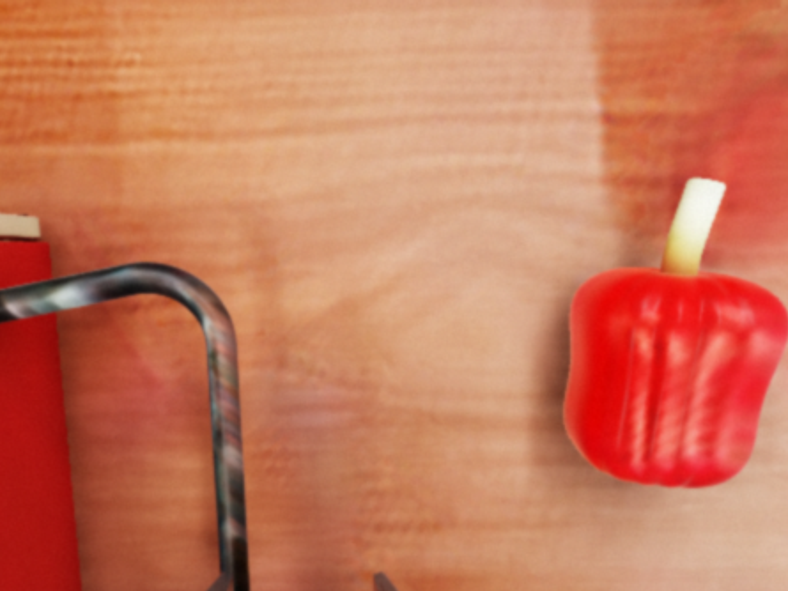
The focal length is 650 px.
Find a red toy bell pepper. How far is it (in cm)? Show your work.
Location: (645, 361)
Opposite edges: (667, 488), (690, 179)
Span in the image = sqrt((690 - 667)**2 + (488 - 179)**2) = 310 px
Actual span ~ 7.6 cm
Depth = focal length * actual span / span in the image = 650 * 7.6 / 310 = 15.9 cm
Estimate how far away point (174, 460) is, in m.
0.202
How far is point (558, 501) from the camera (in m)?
0.199
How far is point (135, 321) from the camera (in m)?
0.196
